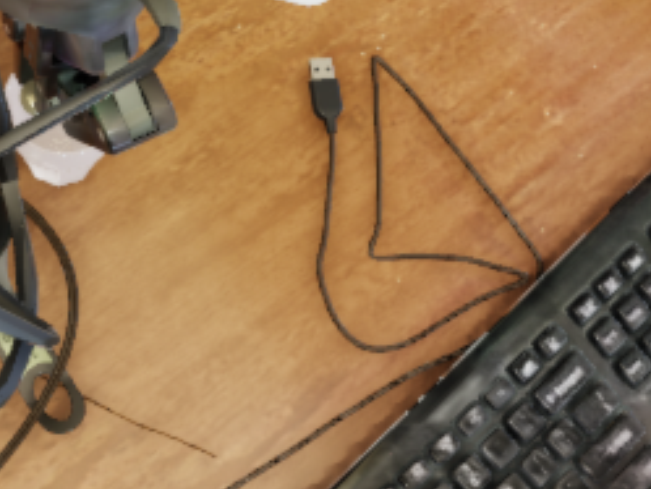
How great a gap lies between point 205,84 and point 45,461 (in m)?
0.20

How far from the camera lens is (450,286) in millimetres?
637

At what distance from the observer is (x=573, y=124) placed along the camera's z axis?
2.235 ft

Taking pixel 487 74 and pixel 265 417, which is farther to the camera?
pixel 487 74

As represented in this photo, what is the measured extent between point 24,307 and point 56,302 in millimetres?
253

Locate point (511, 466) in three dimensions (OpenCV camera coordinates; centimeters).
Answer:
(8.7, 10.4, 59.4)

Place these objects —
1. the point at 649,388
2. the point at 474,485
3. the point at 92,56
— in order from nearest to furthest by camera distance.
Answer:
the point at 92,56 < the point at 474,485 < the point at 649,388

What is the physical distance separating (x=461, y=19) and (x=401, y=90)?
57mm

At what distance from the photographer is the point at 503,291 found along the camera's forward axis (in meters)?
0.64

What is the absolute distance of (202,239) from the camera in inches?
24.26

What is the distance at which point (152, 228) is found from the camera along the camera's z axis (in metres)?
0.61

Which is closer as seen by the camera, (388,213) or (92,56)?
(92,56)

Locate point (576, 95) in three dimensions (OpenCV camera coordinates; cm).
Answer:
(13.7, -8.1, 68.7)

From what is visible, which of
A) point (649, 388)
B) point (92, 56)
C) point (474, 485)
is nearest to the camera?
point (92, 56)

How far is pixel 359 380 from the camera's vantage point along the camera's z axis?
2.009 feet

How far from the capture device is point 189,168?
626 millimetres

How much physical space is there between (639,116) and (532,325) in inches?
5.97

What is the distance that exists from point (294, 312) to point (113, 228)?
0.315 ft

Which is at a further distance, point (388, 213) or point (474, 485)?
point (388, 213)

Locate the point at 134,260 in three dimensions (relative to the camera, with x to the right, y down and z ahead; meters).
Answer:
(-0.091, 0.007, 0.606)

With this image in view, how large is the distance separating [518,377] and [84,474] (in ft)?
0.68

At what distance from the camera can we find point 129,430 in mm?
581

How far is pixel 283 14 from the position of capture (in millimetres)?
663
